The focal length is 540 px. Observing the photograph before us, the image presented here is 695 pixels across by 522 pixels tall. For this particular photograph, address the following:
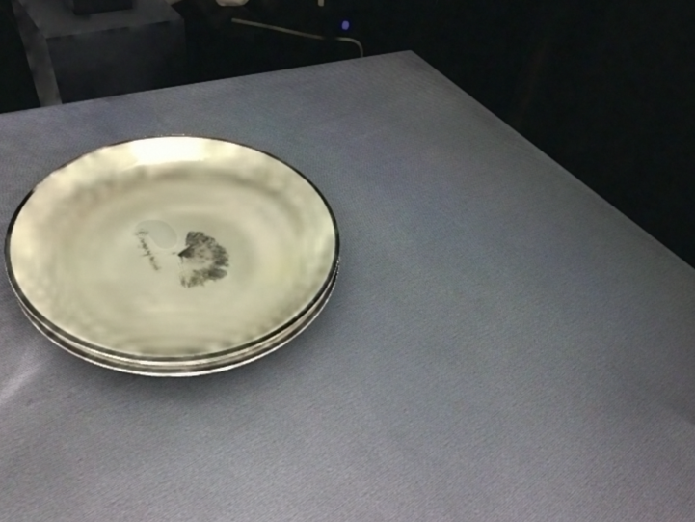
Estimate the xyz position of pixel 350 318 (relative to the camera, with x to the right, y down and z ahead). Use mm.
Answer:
(1, 35, 321)

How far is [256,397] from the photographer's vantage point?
0.274m

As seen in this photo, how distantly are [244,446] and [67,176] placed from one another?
0.194m

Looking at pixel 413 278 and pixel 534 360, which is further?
pixel 413 278

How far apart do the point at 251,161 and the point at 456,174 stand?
0.174 metres

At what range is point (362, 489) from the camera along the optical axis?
0.250 meters

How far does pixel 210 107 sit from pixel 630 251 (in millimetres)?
351

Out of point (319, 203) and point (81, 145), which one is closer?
point (319, 203)

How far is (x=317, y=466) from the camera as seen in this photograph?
254mm

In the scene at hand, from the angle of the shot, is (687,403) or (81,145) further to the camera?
(81,145)

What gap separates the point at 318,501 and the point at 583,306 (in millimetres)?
221

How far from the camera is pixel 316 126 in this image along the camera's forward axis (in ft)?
1.512

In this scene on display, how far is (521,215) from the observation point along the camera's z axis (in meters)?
0.419

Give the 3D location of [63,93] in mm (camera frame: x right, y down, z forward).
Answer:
(-290, -171, 540)

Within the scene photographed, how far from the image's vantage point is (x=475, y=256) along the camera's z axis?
37.8cm

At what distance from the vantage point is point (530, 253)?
0.390 metres

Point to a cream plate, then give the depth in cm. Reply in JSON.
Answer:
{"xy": [223, 235], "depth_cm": 33.0}

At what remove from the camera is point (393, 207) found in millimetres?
401
